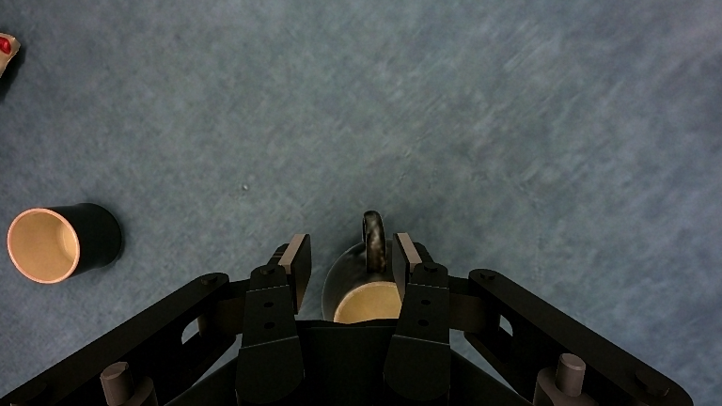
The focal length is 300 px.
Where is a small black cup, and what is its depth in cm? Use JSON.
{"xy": [72, 230], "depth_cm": 22.1}
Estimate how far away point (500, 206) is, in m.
0.238
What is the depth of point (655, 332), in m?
0.240
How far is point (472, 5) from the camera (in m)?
0.224
